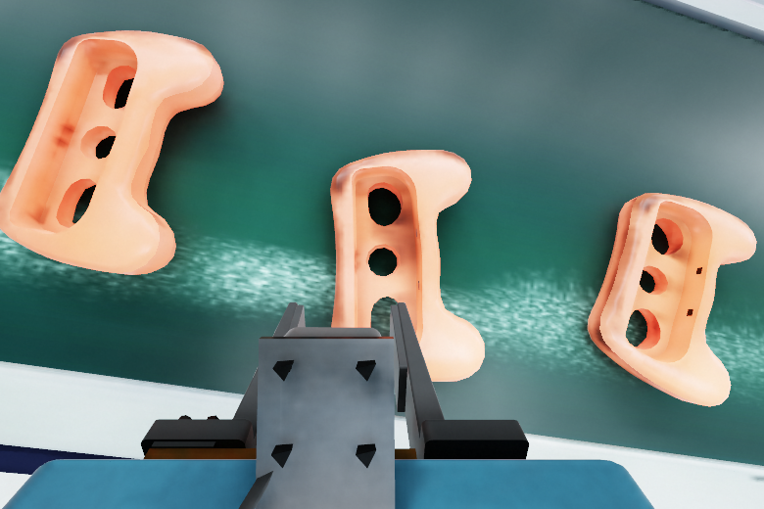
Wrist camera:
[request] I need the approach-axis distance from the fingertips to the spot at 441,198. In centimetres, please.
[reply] 6.3 centimetres
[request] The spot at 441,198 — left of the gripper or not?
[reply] nope
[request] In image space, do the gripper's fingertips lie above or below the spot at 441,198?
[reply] below
